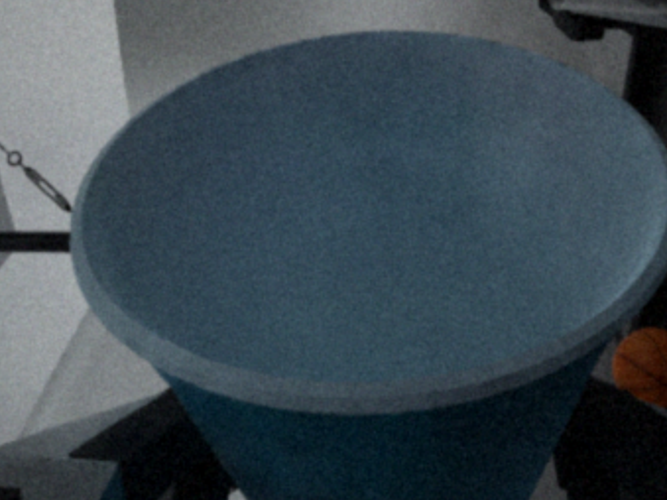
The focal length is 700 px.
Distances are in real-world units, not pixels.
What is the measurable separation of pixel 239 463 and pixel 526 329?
3.08 inches

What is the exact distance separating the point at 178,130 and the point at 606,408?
0.311ft

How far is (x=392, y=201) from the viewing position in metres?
0.154

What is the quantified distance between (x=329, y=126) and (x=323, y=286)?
40mm

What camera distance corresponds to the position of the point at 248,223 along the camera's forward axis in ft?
0.472

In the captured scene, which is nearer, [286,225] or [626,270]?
[626,270]

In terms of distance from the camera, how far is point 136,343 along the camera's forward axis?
0.077 meters

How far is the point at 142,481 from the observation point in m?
0.099

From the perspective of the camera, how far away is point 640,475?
0.328 ft

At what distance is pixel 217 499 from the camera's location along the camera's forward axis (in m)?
0.136

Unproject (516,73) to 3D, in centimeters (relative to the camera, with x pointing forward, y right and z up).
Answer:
(12.6, 3.4, 3.4)

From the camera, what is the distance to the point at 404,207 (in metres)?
0.154

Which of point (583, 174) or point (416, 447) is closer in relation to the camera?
point (416, 447)

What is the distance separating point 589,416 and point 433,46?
8.0 cm

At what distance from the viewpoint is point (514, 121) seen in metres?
0.132

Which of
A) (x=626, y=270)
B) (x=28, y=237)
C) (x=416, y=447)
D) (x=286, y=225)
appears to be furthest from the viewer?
(x=28, y=237)

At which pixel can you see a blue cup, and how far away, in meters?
(309, 294), 0.163 meters

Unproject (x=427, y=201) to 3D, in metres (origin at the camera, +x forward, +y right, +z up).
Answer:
(0.152, 0.021, 0.011)
